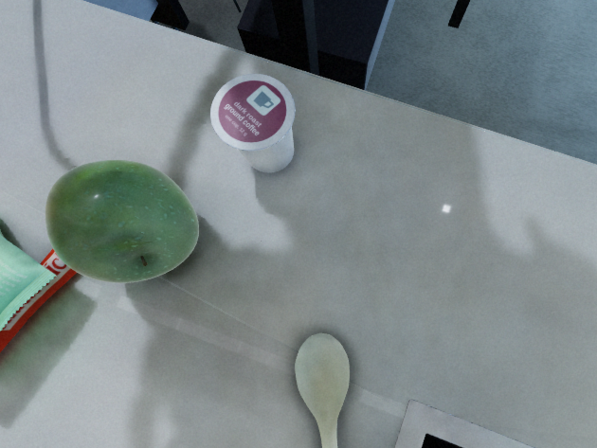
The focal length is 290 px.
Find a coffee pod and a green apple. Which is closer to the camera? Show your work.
Coffee pod: pixel (270, 109), depth ~ 17.0 cm
Green apple: pixel (124, 234), depth ~ 14.4 cm
Depths: 14.4 < 17.0
Closer to the camera: green apple
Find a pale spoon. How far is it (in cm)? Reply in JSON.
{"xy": [321, 391], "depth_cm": 18.4}
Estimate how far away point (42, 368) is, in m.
0.192
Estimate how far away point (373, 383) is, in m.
0.189
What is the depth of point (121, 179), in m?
0.148
